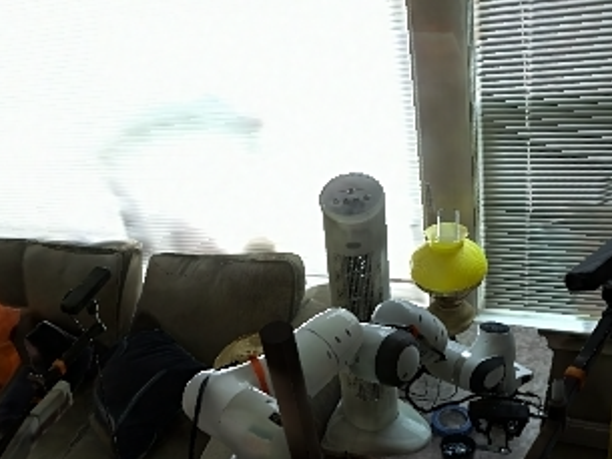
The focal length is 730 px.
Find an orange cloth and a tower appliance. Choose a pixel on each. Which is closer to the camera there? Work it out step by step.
Orange cloth: at (5, 321), depth ≈ 254.4 cm
Tower appliance: at (362, 259), depth ≈ 161.2 cm
Compare the depths: 161.2 < 254.4
Answer: tower appliance
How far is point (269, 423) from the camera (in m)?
1.16
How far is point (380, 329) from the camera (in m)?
1.40
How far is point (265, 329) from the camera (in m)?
0.72
